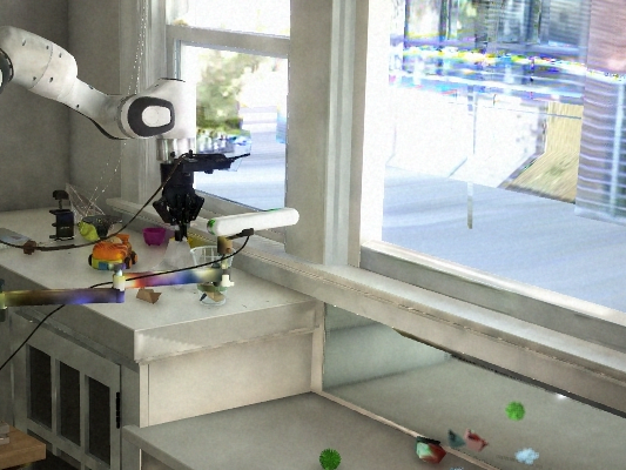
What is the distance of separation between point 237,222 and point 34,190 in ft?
4.702

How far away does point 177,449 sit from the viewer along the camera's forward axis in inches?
92.29

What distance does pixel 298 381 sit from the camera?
8.791 feet

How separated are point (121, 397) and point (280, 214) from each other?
0.564m

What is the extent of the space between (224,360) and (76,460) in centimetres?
42.8

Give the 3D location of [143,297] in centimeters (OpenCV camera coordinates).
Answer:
(-34.9, 13.0, 256.4)

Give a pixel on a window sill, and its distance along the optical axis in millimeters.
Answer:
(396, 293), 2403 millimeters

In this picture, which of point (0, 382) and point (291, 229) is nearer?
point (291, 229)

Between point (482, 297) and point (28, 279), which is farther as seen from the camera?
point (28, 279)

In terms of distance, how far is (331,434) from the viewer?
2.457 m

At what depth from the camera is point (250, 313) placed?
99.53 inches

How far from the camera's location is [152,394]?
2.449 metres

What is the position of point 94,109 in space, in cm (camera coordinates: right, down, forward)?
(-47.5, -27.2, 270.1)

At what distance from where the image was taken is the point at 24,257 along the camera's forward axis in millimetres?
2893

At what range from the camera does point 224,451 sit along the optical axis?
2342 millimetres

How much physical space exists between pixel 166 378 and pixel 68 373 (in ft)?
1.025

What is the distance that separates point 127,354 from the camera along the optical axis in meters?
2.395

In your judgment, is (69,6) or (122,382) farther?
(69,6)

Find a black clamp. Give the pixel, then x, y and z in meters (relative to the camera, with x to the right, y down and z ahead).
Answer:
[61,217], at (-0.619, -0.042, 3.058)
